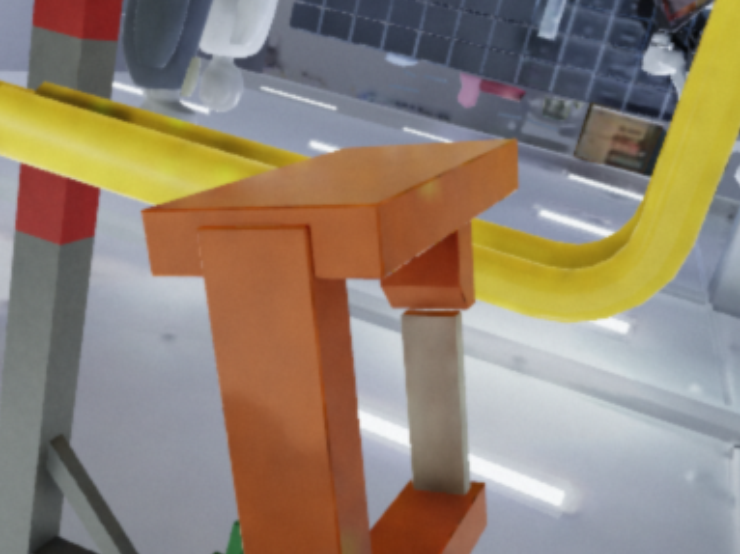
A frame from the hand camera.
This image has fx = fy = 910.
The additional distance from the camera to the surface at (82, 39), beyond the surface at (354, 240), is 33.3 centimetres.
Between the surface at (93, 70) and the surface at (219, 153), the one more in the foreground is the surface at (219, 153).
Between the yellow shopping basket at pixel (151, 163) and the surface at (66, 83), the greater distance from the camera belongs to the surface at (66, 83).
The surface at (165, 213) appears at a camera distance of 10.5 centimetres.
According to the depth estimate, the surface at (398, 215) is 10.0 centimetres from the camera.
